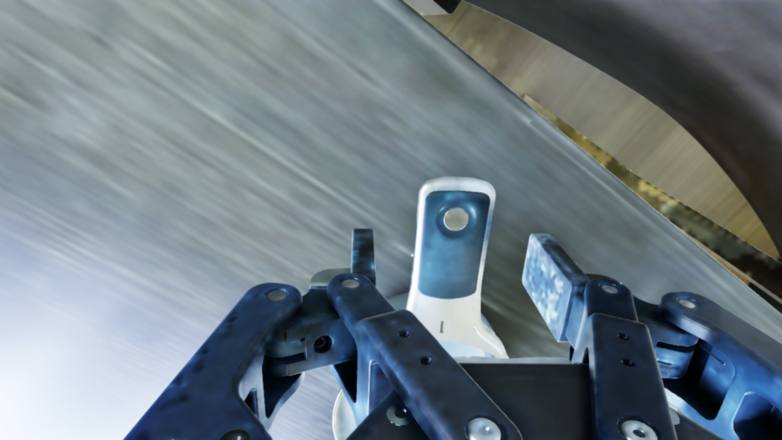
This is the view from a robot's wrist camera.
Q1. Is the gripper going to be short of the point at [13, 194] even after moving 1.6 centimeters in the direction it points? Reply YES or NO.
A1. YES

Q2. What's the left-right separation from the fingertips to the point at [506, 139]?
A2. Right by 3.1 centimeters

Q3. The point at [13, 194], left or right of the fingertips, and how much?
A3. Left by 18.5 centimeters

